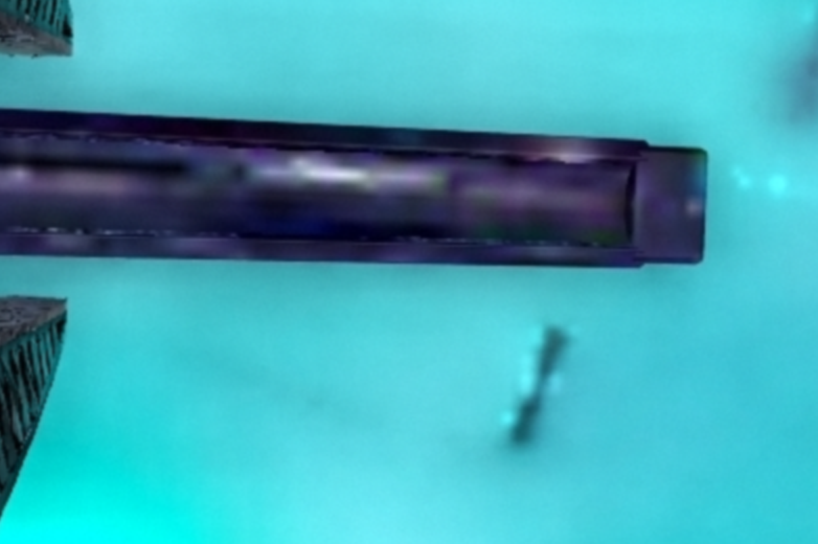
1. Which way is the long dark bar near (649, 201) from the hand, and how far along each of the hand's axes?
right by 82 mm / down by 4 mm / forward by 59 mm
2. Forward distance along the gripper's axis, fingertips to pixel (561, 82)?
62 mm
3. Give the along-axis distance from the fingertip plane to pixel (760, 530).
80 mm
4. which direction should the robot hand go, and how much, to face pixel (561, 82) straight on
right by 67 mm / up by 16 mm
